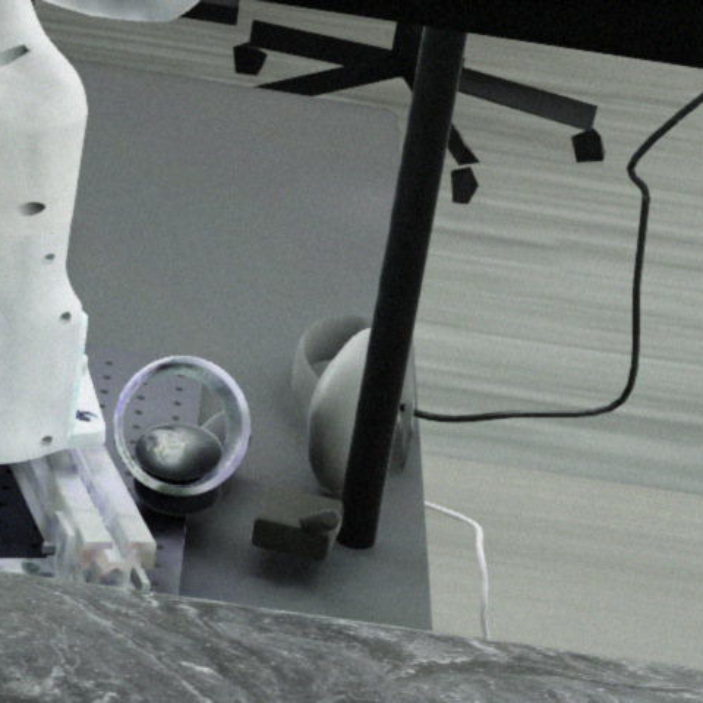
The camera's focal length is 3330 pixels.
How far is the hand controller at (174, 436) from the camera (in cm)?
208.1
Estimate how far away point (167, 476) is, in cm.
208.0
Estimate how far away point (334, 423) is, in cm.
213.3
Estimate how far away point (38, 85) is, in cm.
192.2
